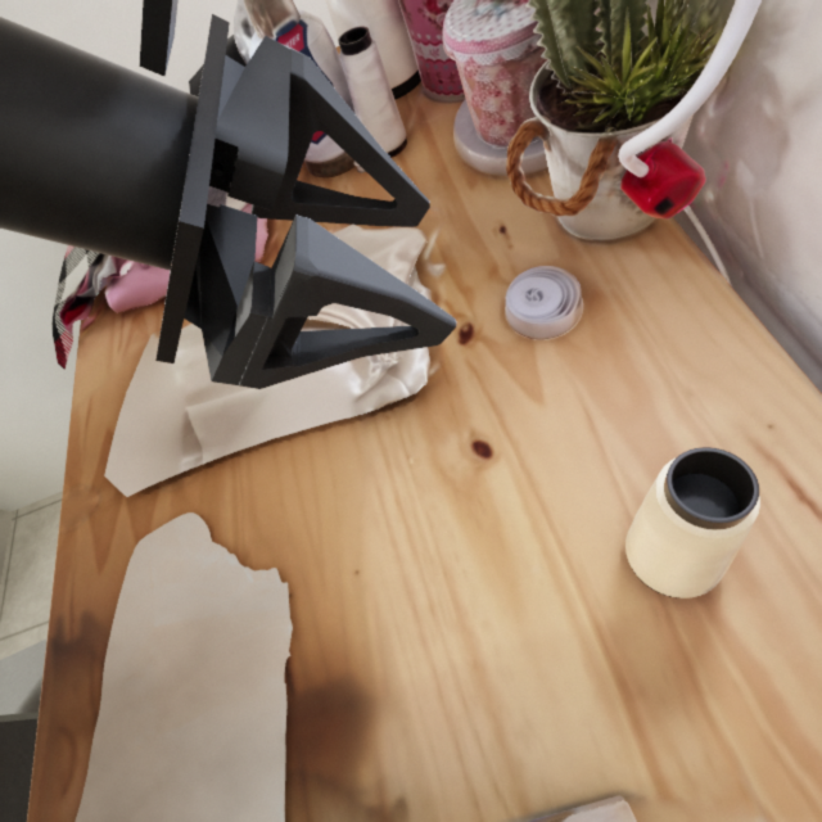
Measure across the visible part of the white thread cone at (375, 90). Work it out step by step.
Real size ≈ 4.1 cm
Edges: (352, 99), (390, 86)
Size in the image = √((390 − 352)² + (99 − 86)²) = 40 px
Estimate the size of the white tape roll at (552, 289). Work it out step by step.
Real size ≈ 5.9 cm
Edges: (506, 303), (582, 303)
Size in the image = 582 − 506 = 76 px
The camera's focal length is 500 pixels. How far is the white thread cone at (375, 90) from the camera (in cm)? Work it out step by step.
Depth = focal length × real size / size in the image = 500 × 4.1 / 40 = 51.2 cm
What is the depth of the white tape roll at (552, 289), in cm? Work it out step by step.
Depth = focal length × real size / size in the image = 500 × 5.9 / 76 = 38.8 cm
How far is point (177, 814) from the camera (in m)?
0.319
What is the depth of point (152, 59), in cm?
12.7
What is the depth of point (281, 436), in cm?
41.8
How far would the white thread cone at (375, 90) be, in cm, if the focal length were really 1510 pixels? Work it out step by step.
Depth = focal length × real size / size in the image = 1510 × 4.1 / 40 = 154.8 cm
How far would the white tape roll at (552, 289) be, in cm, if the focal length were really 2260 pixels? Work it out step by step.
Depth = focal length × real size / size in the image = 2260 × 5.9 / 76 = 175.4 cm
